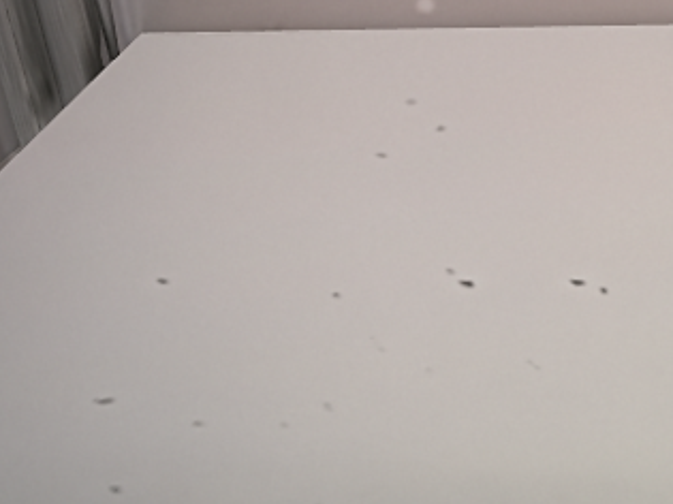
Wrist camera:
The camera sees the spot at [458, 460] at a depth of 12.4 inches.
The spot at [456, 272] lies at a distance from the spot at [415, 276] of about 0.4 inches.
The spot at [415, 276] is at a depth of 14.7 inches.
